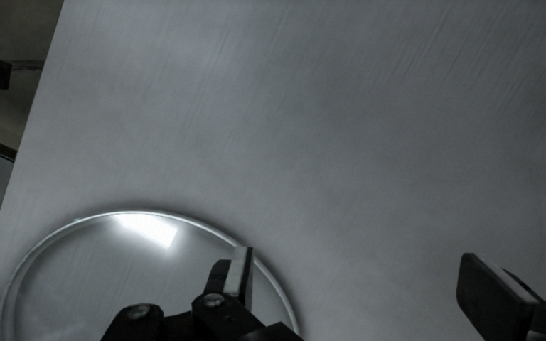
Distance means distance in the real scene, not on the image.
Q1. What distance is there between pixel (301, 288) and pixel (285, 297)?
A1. about 0.7 inches

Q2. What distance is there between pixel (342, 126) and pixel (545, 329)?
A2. about 8.2 inches

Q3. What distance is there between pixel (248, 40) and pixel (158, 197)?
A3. about 5.2 inches

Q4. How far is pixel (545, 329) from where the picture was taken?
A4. about 4.1 inches

